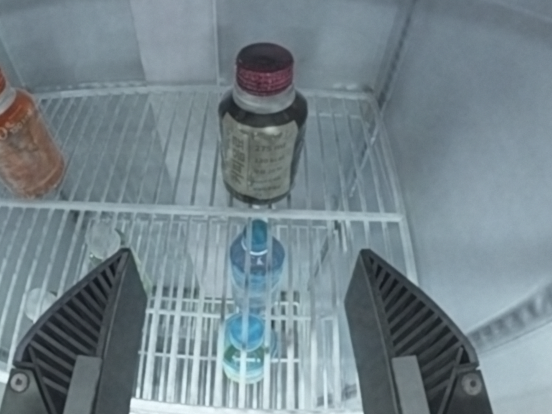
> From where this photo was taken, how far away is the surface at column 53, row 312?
about 8.2 centimeters
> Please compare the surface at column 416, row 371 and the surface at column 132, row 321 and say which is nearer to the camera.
the surface at column 416, row 371
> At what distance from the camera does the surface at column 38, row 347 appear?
about 7.4 centimeters
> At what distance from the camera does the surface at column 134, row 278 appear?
about 10.4 centimeters
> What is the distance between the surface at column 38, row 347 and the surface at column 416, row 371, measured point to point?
about 9.1 centimeters
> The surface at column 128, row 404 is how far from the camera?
about 8.8 centimeters
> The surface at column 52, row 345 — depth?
about 7.6 centimeters
